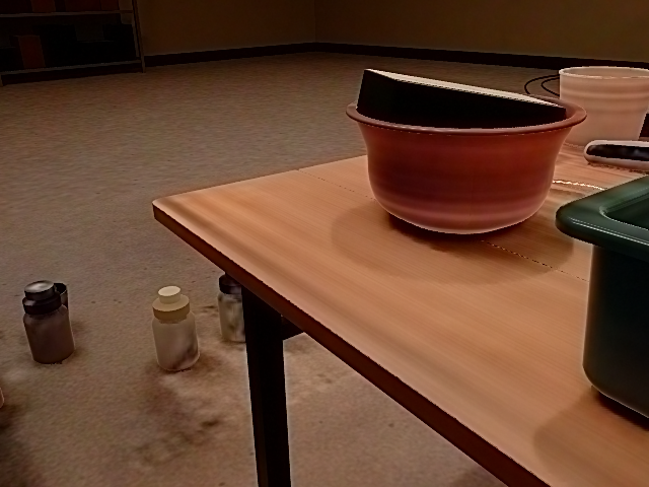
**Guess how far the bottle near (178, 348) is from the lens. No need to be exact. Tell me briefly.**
Close to 102 centimetres.

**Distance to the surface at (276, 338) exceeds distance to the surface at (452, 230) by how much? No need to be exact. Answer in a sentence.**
My estimate is 12 centimetres.

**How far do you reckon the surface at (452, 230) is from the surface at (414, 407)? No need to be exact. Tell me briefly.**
approx 17 centimetres

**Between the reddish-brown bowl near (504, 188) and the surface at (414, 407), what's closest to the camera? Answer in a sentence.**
The nearer one is the surface at (414, 407).

